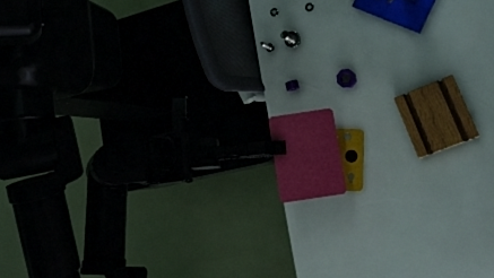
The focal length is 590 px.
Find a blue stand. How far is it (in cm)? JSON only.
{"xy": [410, 2], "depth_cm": 123.7}
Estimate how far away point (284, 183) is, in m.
1.16
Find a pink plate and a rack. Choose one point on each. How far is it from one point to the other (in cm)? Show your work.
Pink plate: at (306, 179), depth ≈ 115.7 cm
Rack: at (444, 109), depth ≈ 117.7 cm
Offset across the image ≈ 30.6 cm
Depth offset = 117.7 − 115.7 = 2.0 cm
Distance = √(offset across the image² + depth offset²) = √(30.6² + 2.0²) = 30.7 cm
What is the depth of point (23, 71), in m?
0.97
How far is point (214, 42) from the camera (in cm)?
128.5
